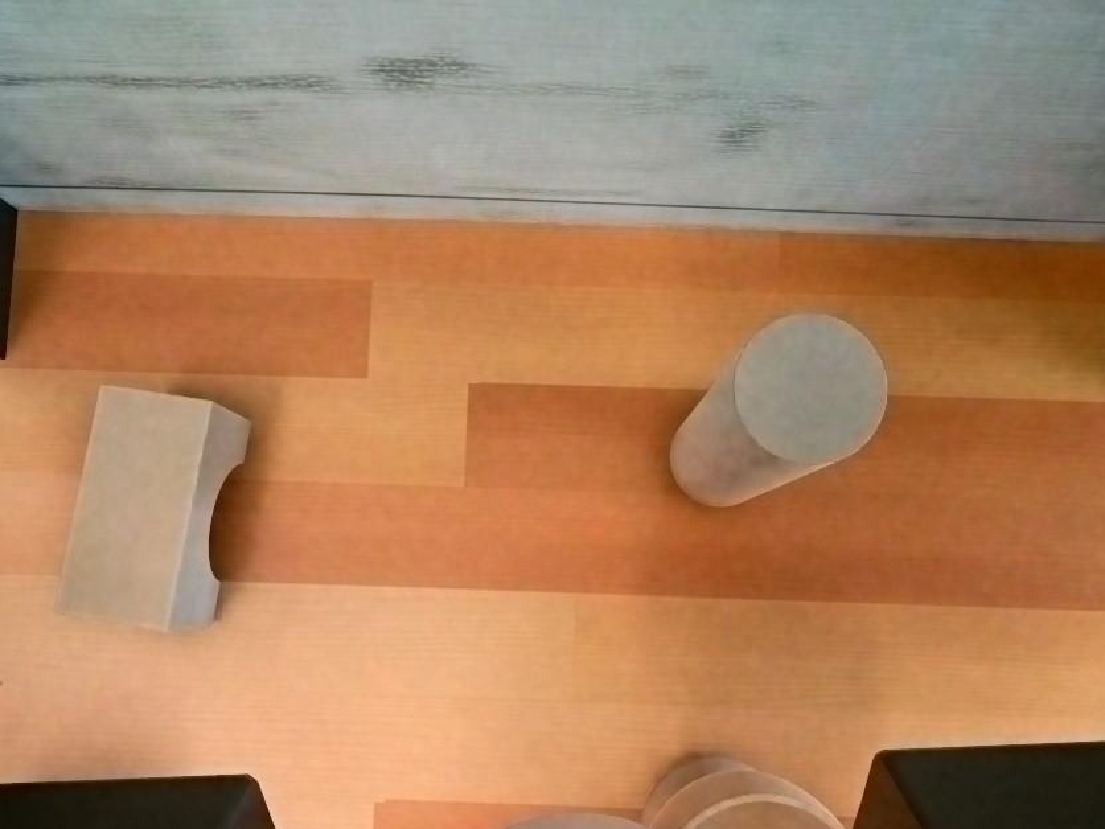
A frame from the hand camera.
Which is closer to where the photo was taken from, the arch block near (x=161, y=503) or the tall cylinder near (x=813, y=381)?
the tall cylinder

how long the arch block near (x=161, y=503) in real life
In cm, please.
5.9 centimeters

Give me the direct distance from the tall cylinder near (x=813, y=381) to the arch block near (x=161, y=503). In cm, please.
16.0 centimeters

